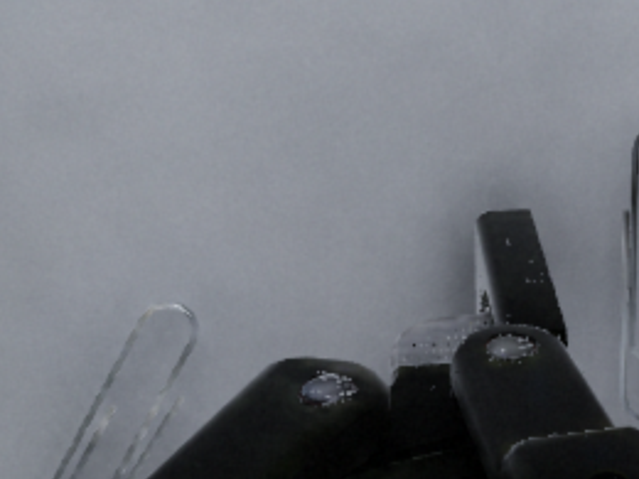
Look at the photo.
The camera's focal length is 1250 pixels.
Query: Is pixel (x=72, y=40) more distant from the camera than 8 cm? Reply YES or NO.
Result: YES
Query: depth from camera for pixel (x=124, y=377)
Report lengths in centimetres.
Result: 18.9 cm
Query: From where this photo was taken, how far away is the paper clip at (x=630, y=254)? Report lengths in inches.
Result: 6.9 in
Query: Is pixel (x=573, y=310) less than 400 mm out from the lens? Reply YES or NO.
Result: YES
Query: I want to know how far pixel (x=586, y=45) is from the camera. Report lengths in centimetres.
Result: 16.5 cm
